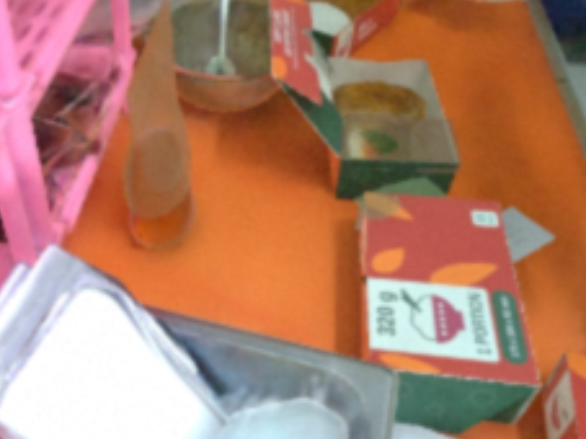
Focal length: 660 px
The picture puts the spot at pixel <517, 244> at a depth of 0.63 m.
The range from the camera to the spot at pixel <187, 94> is 0.69 m.
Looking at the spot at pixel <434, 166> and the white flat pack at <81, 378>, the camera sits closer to the white flat pack at <81, 378>.
